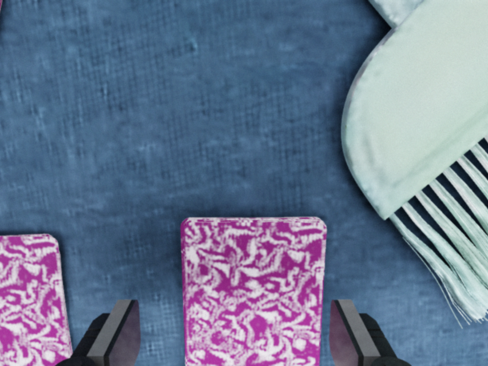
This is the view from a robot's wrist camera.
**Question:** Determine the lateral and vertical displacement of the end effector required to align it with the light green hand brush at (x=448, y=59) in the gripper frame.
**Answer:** Right 7.6 centimeters / up 9.7 centimeters

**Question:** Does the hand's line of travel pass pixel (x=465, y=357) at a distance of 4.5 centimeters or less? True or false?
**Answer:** False

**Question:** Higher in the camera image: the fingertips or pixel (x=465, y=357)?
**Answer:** The fingertips

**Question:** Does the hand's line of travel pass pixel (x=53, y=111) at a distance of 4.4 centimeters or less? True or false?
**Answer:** False

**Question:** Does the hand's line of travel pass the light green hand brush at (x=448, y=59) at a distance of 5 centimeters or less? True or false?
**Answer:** False

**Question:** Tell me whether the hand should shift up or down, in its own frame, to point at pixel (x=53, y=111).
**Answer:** Up

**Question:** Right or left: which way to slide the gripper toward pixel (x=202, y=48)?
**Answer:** Left

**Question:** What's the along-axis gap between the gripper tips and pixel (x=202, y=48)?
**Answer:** 1.9 centimeters

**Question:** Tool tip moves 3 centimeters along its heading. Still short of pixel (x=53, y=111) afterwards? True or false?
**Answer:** False

